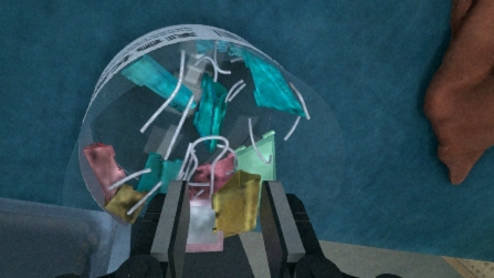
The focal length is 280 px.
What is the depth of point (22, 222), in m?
0.323
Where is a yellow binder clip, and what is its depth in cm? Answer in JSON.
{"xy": [244, 187], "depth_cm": 12.4}
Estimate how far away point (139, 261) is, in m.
0.075
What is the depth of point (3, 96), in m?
0.126
